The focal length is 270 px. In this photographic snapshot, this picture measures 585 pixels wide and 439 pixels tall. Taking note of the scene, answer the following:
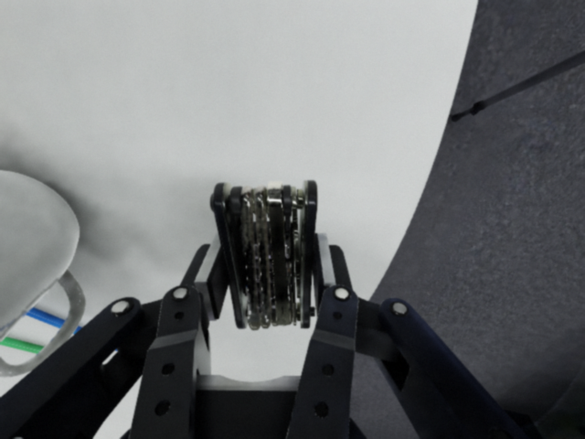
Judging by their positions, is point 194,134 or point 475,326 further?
point 475,326

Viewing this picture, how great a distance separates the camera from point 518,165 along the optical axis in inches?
36.96

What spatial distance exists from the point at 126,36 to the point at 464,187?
1.104 metres

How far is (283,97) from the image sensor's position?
0.157 m

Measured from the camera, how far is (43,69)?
0.497 feet

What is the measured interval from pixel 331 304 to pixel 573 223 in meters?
1.457

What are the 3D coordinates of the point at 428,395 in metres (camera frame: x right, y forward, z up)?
(0.036, 0.072, -0.047)

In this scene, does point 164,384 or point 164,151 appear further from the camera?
point 164,151

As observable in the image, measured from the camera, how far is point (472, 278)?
4.010 ft

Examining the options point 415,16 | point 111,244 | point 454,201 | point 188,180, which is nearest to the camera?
point 415,16

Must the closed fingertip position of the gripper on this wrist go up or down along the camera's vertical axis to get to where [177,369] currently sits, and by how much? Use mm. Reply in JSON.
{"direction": "down", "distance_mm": 23}

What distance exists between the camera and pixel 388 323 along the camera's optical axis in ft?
0.283

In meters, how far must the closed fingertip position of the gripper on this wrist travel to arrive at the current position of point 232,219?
0.032

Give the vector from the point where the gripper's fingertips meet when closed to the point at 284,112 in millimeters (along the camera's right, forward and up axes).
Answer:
(6, 20, 78)

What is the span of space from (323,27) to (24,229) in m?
0.194

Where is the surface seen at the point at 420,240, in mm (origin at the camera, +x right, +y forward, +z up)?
(523, 1113, -84)

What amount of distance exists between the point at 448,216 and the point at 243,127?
109.0cm

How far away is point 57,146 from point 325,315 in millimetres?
200

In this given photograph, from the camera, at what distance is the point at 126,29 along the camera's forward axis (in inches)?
5.56

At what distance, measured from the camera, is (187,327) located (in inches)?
3.29

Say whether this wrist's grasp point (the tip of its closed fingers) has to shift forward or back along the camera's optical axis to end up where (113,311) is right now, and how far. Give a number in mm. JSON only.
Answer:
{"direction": "back", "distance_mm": 54}

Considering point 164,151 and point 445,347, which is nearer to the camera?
point 445,347

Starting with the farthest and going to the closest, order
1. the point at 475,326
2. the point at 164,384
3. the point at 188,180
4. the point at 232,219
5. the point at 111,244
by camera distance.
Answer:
the point at 475,326, the point at 111,244, the point at 188,180, the point at 232,219, the point at 164,384

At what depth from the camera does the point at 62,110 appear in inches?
6.41

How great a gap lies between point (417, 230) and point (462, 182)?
0.771ft

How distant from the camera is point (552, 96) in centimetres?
82.3

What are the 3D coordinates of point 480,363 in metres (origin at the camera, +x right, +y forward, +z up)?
(1.090, 1.575, -0.836)
